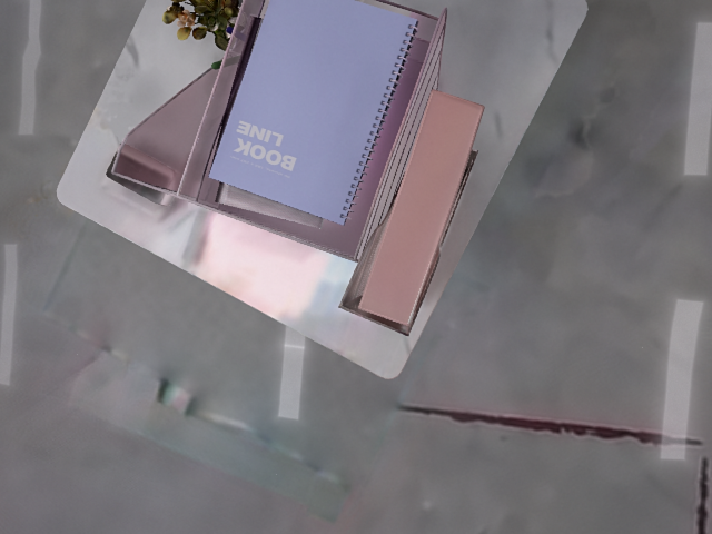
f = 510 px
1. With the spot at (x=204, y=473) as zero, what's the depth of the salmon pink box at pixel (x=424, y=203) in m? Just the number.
-1.14
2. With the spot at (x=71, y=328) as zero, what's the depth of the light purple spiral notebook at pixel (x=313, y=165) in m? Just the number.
-1.11
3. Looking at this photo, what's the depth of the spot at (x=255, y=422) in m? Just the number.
1.65
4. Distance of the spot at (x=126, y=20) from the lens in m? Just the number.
1.71
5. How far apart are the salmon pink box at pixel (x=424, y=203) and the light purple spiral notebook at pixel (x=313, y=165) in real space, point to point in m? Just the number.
0.16
